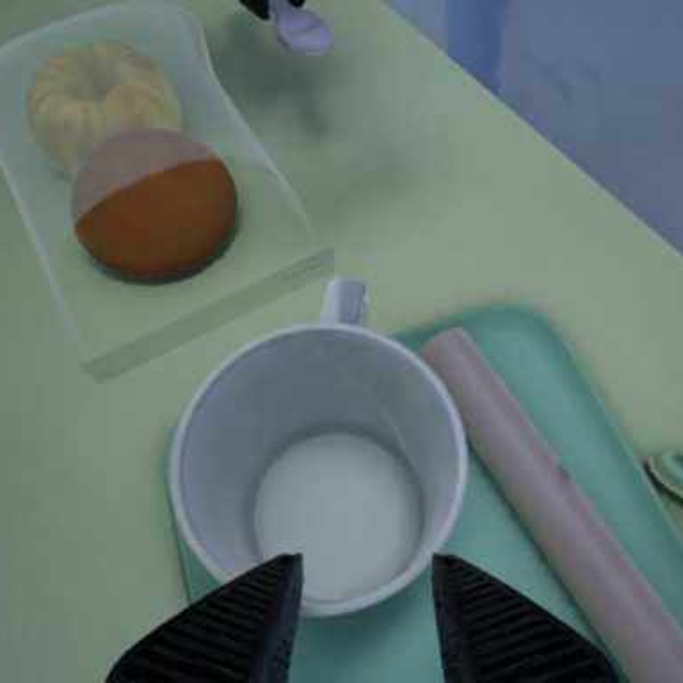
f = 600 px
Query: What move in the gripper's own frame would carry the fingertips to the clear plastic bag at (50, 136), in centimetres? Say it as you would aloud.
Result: Left by seventeen centimetres, up by eleven centimetres, forward by twenty-one centimetres.
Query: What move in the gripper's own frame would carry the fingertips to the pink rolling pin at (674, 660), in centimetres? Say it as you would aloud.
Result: Right by twelve centimetres, down by nine centimetres, forward by six centimetres.
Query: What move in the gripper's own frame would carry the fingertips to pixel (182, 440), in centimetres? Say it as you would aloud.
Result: Left by six centimetres, up by one centimetre, forward by five centimetres.
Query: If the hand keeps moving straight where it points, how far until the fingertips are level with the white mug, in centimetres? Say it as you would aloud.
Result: Fourteen centimetres.
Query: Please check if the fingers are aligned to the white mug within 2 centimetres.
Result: No.
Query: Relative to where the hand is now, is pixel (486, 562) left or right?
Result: Right.
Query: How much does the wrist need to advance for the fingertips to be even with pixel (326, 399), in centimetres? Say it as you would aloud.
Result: Twelve centimetres.
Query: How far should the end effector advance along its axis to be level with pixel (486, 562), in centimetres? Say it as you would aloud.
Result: Eleven centimetres.
